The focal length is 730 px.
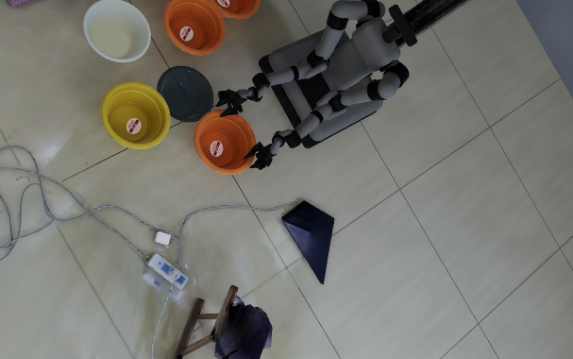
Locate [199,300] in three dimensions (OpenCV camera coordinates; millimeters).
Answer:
(-365, 510, 3062)

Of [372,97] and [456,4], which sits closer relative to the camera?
[456,4]

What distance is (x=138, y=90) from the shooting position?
310.8 centimetres

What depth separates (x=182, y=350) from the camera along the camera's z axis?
295.7 centimetres

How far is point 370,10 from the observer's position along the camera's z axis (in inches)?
121.01

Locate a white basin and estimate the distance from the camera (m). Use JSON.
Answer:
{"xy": [119, 24], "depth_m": 3.239}

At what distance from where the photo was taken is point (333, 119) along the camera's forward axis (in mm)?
3429

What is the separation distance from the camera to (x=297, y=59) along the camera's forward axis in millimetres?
3420

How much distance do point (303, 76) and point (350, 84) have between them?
0.25 metres

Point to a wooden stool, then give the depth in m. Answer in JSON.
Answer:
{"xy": [184, 350], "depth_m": 2.951}

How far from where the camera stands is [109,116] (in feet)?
10.20

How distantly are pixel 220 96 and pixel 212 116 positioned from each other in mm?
146

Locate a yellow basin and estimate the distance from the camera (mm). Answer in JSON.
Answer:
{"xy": [138, 108], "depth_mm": 3182}

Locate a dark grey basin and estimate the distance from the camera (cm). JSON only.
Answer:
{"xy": [185, 105], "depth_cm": 329.6}

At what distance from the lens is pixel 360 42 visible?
3094 millimetres

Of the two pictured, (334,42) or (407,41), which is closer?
(407,41)

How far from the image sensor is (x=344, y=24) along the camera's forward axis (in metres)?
3.06

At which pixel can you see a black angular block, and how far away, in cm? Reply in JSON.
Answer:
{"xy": [311, 231], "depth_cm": 341.5}

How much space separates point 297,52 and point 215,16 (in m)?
0.42

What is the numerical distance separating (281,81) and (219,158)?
1.504ft

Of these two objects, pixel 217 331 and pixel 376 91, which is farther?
pixel 376 91

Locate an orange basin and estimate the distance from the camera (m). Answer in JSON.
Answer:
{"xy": [205, 37], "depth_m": 3.432}

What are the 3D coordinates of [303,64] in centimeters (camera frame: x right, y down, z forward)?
(7.5, -50.4, 319.6)
